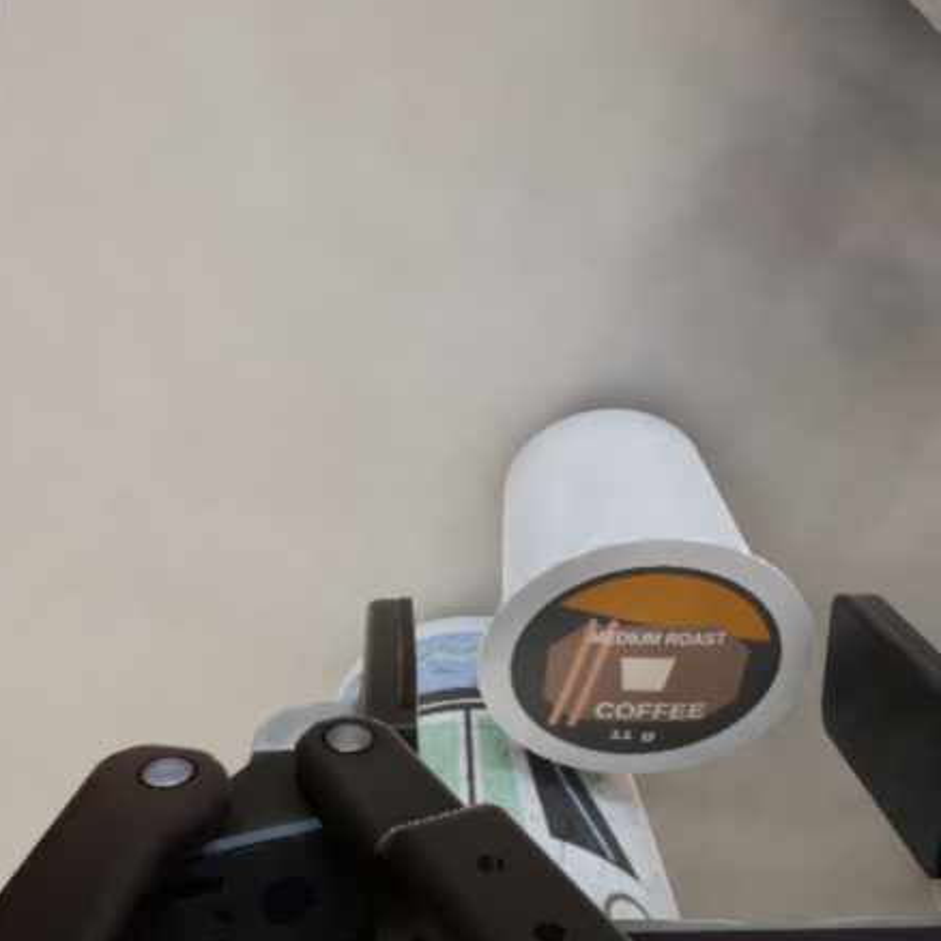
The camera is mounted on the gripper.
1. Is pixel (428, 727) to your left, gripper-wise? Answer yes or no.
yes
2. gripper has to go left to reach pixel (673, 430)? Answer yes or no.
no
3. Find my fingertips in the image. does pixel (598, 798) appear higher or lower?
lower
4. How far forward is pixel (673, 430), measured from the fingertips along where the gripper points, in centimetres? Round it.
3 centimetres
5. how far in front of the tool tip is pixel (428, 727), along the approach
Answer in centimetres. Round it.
3 centimetres
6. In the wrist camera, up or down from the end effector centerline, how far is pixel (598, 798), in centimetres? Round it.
down 4 centimetres
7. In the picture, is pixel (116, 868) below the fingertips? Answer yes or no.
yes
